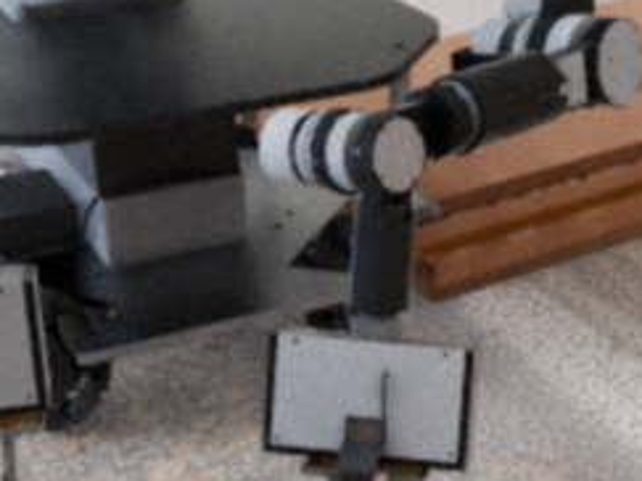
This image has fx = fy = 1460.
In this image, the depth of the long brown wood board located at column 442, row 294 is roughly 59.4 inches.
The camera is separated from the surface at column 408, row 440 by 39.0 inches.
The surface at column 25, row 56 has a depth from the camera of 50.7 inches.
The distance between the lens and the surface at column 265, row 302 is 49.3 inches.
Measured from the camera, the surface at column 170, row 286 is 50.8 inches away.
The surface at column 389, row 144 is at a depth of 39.1 inches.
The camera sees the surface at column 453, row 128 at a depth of 42.4 inches.
